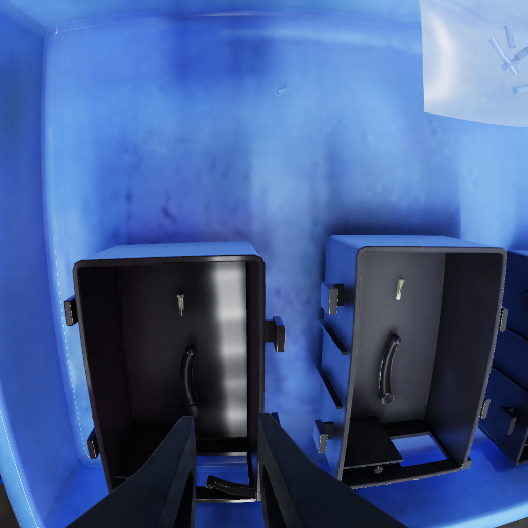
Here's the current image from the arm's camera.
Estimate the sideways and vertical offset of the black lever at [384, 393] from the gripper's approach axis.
96 mm to the right, 63 mm down
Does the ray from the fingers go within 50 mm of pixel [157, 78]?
No
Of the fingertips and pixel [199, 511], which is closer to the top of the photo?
The fingertips
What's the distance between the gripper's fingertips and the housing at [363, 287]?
134 mm
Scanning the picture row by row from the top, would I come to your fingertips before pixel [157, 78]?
No
